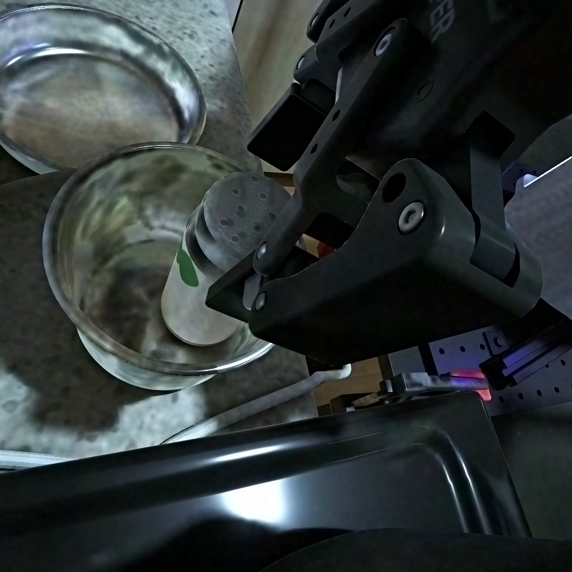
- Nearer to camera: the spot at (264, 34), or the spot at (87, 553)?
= spot at (87, 553)
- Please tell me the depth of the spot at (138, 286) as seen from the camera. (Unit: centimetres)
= 25.0
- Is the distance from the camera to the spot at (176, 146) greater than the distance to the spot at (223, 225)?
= Yes
